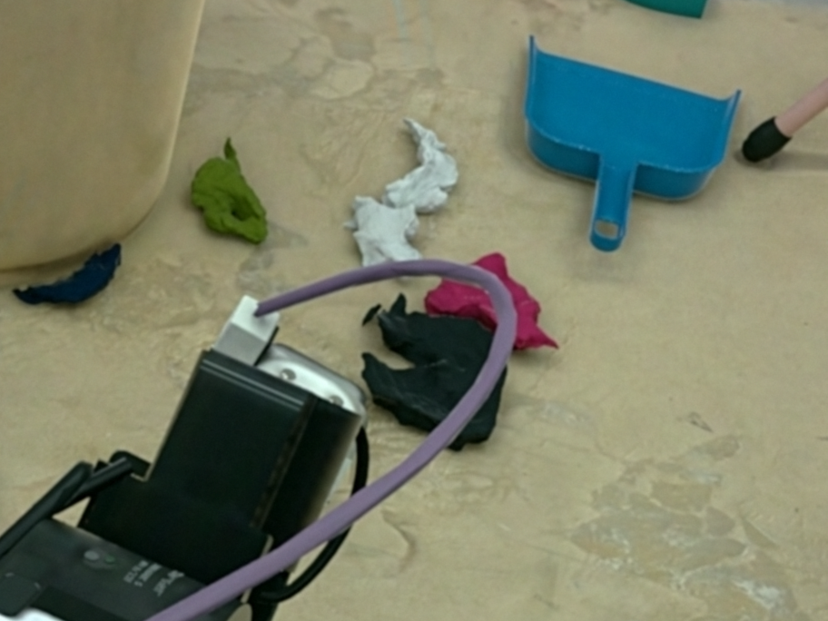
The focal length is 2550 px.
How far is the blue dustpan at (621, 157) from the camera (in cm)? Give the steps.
Real size: about 9.8 cm
Endpoints: (525, 132), (707, 180)
Apparent size = sqrt((707 - 525)^2 + (180 - 132)^2) = 188 px
Distance = focal length * real size / apparent size = 2550 * 9.8 / 188 = 132.9 cm
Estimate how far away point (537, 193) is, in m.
1.328
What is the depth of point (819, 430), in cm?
123.5
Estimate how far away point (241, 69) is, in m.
1.360
